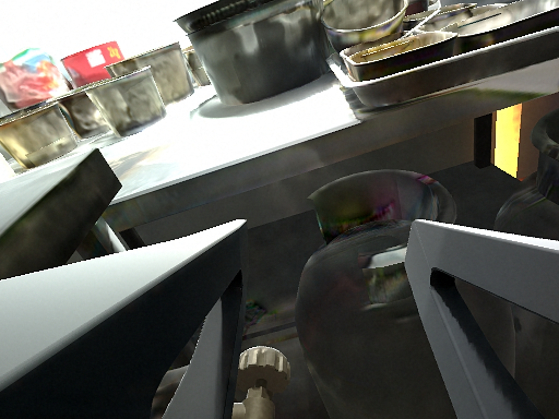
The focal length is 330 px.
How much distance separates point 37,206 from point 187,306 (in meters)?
0.25

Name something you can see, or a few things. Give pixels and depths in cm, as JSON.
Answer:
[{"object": "metal tray", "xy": [531, 48], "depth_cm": 31.2}, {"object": "dark grey pot", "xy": [252, 70], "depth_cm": 52.5}]

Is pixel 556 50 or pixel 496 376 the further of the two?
pixel 556 50

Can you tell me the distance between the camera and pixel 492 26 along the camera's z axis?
0.39 metres

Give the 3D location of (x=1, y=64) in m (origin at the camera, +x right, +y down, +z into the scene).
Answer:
(-0.721, -0.376, 0.853)

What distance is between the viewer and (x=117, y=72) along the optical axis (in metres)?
0.76

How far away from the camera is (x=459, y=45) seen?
0.34m

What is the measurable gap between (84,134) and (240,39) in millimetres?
500

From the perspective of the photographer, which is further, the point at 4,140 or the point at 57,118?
the point at 57,118

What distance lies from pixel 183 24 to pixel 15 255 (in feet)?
1.50

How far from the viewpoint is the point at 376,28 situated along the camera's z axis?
48.2 cm

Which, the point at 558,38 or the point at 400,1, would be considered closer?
the point at 558,38

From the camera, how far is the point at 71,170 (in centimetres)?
26.9

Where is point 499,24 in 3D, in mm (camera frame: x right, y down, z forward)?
(261, -219, 389)

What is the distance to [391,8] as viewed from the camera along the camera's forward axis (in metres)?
0.54

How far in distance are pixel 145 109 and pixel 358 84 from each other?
46.6 cm

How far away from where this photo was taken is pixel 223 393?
6.0cm

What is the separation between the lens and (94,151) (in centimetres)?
30.4
